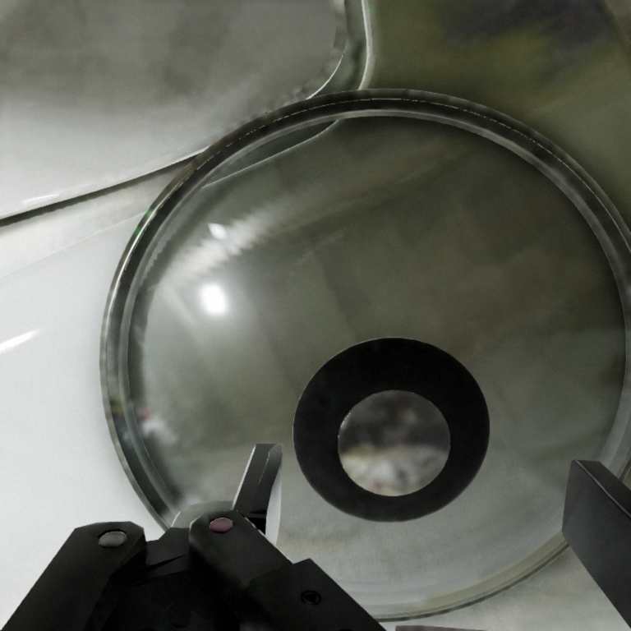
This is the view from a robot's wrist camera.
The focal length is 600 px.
How far back from the lens is the spot at (426,382) in millimeters?
155
Is the spot at (71,414) out past 300 mm from the camera?
nope
In this picture, how far from the camera is the spot at (128,155) in millimeters?
217
